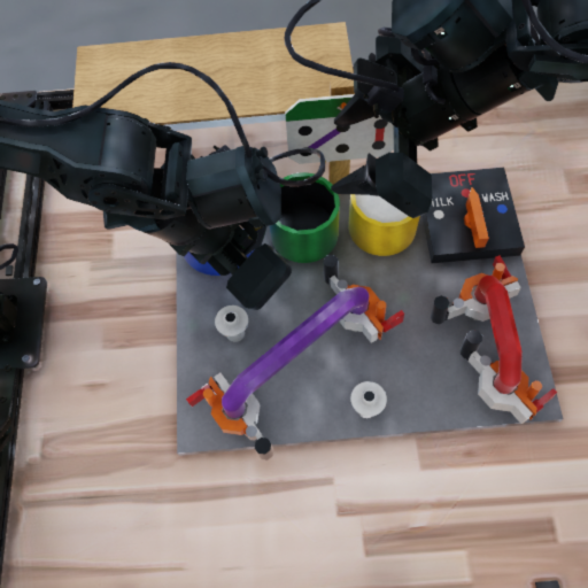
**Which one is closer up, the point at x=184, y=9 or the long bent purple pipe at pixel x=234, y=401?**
the long bent purple pipe at pixel x=234, y=401

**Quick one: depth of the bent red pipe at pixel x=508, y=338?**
0.705 m

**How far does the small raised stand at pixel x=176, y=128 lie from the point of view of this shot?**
0.810 m

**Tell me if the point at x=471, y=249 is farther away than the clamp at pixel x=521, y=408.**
yes

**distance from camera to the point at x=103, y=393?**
0.822 m

